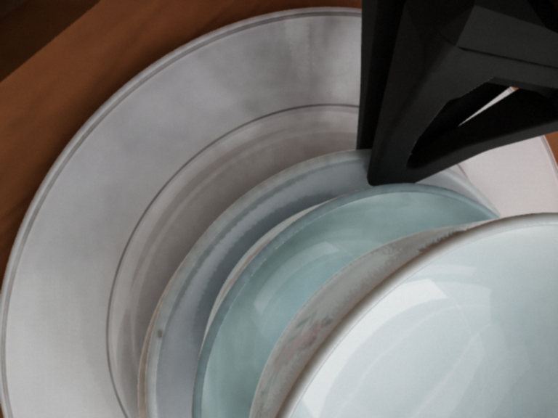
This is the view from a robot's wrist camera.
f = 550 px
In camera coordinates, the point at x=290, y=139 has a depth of 213 mm.
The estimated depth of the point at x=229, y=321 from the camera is 181 mm.
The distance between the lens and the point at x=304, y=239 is 187 mm.
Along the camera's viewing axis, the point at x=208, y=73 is 186 mm out.
